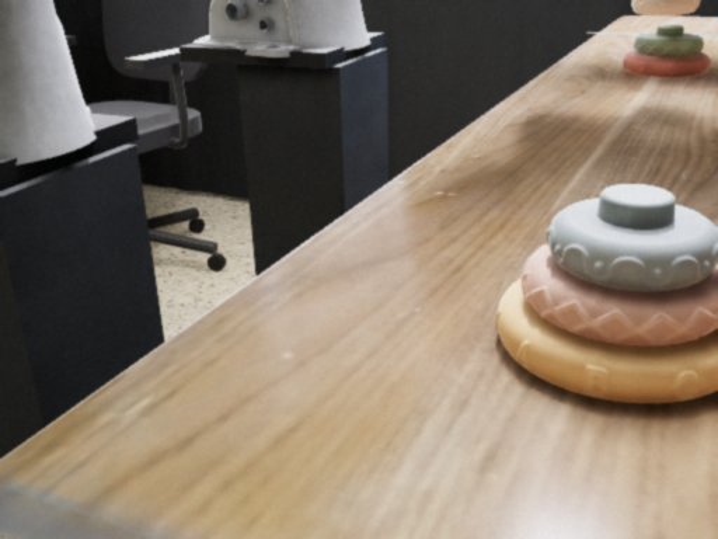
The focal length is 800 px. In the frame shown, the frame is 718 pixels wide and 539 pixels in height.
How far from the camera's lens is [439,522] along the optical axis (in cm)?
22.4

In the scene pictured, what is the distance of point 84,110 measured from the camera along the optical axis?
589 mm

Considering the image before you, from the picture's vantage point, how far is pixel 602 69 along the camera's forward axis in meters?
0.848

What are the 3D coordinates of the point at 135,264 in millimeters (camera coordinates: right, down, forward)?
(-180, -4, 642)

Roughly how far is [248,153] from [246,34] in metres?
0.146

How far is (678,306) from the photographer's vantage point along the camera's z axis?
0.268 m

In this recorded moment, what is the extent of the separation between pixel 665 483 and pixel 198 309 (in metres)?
2.140

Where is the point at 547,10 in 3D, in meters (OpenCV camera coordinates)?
(0.568, -0.780, 2.402)

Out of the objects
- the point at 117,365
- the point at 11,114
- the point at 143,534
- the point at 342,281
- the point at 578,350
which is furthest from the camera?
the point at 117,365

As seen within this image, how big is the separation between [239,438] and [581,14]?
93.09 inches

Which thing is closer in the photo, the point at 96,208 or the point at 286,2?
the point at 96,208

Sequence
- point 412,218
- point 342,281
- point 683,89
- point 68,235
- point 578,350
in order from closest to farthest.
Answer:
point 578,350, point 342,281, point 412,218, point 68,235, point 683,89

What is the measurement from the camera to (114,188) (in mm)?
607

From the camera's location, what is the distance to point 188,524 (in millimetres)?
226

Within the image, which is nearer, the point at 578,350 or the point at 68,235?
the point at 578,350

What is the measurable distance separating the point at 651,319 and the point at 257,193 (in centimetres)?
81.2

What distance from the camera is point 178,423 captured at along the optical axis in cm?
27.2

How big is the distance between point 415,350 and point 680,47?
0.615m

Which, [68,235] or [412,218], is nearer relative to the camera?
[412,218]

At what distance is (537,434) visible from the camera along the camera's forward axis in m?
0.260

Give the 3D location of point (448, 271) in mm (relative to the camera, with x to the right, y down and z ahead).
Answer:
(43, 1, 381)

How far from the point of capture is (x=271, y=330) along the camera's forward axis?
0.331m

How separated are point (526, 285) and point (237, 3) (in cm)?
74.5
